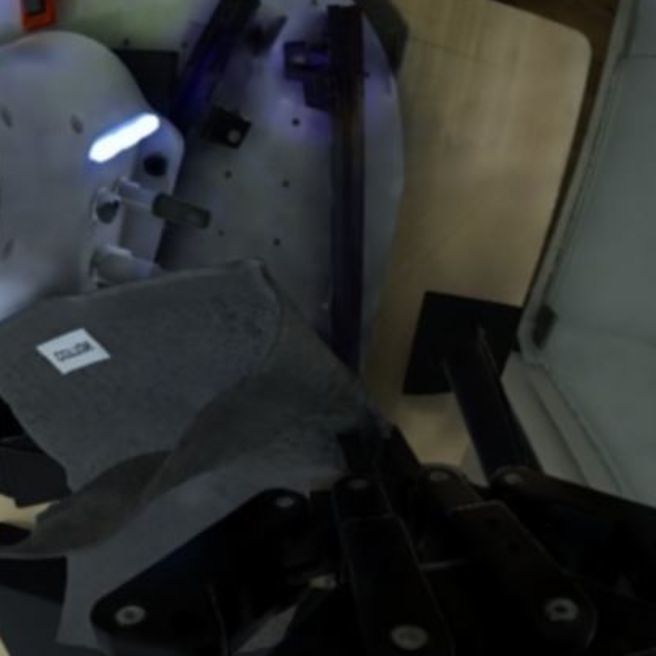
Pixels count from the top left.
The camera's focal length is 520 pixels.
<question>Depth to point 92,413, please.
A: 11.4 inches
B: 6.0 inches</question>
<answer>A</answer>
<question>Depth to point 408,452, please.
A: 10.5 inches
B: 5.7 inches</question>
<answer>B</answer>
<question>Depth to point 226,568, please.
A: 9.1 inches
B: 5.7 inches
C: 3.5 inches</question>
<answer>C</answer>
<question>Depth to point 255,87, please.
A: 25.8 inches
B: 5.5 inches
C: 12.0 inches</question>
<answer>C</answer>
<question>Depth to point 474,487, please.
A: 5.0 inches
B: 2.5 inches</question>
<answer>A</answer>
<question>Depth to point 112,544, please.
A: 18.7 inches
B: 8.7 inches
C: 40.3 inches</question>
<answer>B</answer>
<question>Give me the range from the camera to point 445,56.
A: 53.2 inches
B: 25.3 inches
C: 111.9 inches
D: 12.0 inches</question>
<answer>D</answer>
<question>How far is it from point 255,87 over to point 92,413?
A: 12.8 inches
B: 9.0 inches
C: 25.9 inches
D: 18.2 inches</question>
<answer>B</answer>
